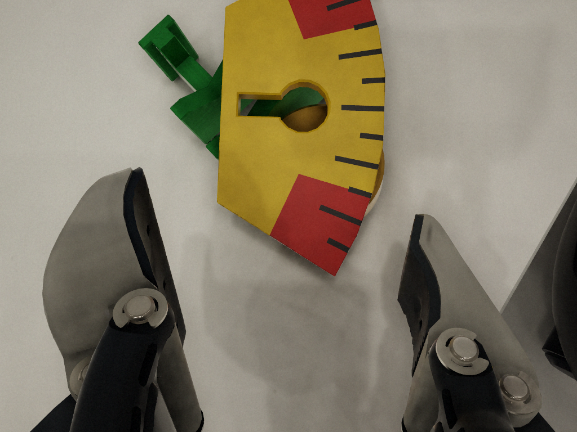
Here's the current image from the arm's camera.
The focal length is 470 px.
Which way is the scale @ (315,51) from the fingertips, left or right, and how far? -> 0.003 m to the right.
Please find the distance between the green bracket @ (169,34) and the gripper's fingertips. -> 0.076 m.
Given the gripper's current pointing direction, how far ahead of the fingertips is the scale? -> 0.038 m.
Must the jaws be moved left so they line up with the spot at (203,260)? Yes or no? -> Yes.
closer to the fingers: the spot at (554,61) or the spot at (160,36) -> The spot at (160,36).
